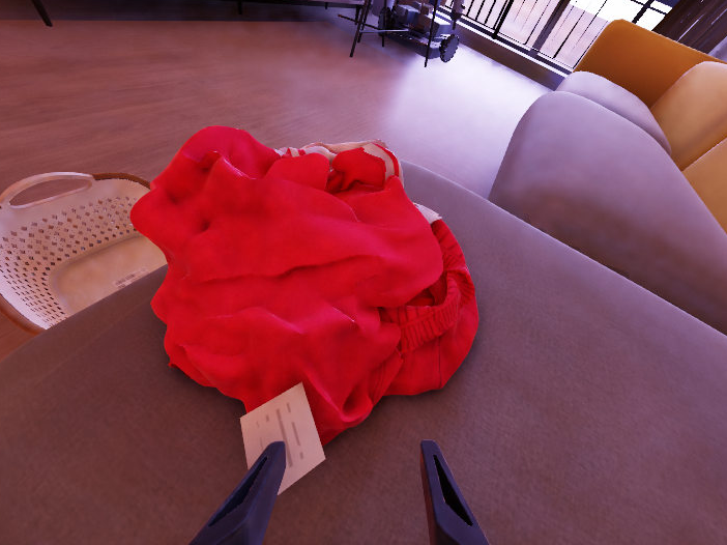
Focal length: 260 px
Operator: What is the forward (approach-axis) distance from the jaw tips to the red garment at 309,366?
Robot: about 49 millimeters
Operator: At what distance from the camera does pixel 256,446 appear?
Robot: about 108 millimeters
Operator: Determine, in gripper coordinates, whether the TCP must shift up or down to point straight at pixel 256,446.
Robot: down
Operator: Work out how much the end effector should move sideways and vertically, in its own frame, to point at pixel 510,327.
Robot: 119 millimeters to the right, then 24 millimeters down
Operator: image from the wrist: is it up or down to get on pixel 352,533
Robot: down
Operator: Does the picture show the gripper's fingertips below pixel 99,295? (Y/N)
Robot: Y
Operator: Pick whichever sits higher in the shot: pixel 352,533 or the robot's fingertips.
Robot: the robot's fingertips
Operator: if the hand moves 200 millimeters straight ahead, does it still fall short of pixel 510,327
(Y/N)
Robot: N
